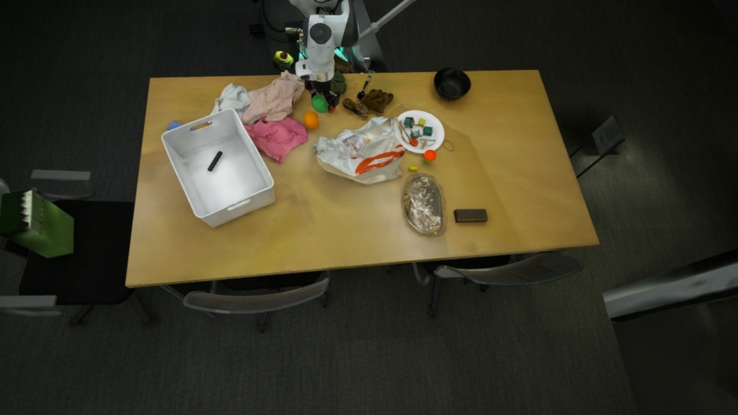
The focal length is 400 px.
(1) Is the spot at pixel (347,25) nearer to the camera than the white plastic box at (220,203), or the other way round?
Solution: spot at pixel (347,25)
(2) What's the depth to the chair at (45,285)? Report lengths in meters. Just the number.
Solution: 1.7
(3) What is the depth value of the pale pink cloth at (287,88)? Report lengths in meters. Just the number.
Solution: 1.7
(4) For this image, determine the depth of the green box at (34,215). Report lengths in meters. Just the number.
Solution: 1.5
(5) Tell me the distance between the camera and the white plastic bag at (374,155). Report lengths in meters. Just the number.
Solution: 1.6
